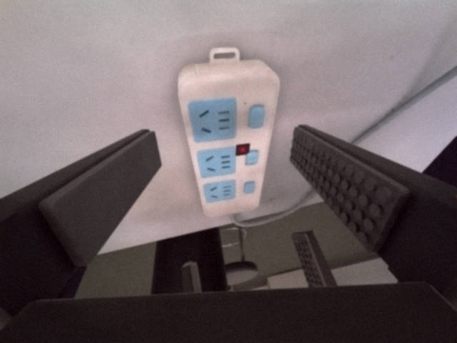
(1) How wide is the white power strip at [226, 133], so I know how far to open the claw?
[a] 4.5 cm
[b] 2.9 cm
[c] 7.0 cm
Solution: [c] 7.0 cm
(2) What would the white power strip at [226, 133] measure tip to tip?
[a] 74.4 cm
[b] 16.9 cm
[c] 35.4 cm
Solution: [b] 16.9 cm
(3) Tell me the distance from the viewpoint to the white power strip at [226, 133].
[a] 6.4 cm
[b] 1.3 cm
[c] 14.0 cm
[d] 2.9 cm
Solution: [c] 14.0 cm
